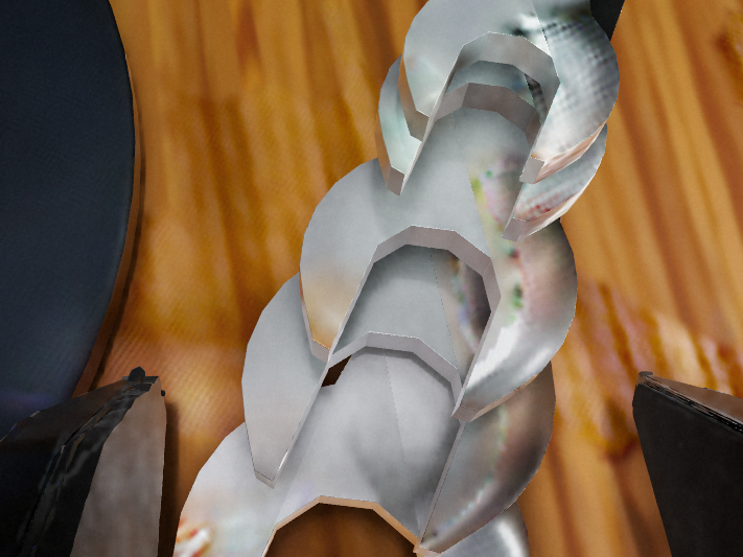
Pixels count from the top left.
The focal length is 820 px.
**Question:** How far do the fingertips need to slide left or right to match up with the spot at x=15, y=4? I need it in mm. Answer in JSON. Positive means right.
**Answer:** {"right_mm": -59}

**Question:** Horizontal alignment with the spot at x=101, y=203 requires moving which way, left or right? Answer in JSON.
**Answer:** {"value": "left"}

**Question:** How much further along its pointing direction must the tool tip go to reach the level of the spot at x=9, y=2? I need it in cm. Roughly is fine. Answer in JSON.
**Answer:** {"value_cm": 5}

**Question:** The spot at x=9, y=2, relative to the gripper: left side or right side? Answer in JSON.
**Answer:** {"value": "left"}

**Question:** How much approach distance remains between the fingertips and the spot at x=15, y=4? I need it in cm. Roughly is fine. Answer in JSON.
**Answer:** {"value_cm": 5}

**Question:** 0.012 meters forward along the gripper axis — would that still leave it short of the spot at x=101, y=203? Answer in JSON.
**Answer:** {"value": true}

